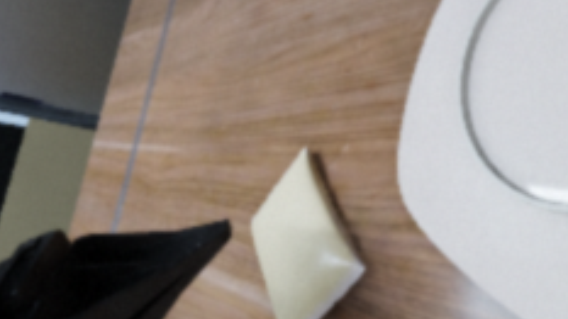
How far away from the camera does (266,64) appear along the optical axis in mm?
472

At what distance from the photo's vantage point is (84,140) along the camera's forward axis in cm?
199.8

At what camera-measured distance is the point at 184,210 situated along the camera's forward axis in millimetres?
555

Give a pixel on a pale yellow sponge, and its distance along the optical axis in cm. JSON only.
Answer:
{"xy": [303, 215], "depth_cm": 35.3}

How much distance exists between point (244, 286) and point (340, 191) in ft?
0.411

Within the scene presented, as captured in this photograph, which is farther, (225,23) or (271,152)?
(225,23)

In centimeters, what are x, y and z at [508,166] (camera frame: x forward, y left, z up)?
(21.5, -9.5, -0.3)

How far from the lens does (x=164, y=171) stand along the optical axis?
24.53 inches

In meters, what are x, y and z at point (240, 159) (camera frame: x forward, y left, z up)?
(0.477, 0.034, 0.002)

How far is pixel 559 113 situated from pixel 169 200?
45.9 centimetres

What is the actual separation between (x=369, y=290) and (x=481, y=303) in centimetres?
7.9

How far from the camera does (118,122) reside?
0.823 meters

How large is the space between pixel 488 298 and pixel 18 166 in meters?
1.906

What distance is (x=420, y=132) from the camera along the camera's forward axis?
0.276m

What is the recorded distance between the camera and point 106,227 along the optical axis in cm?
75.5

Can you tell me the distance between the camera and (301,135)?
1.320 feet
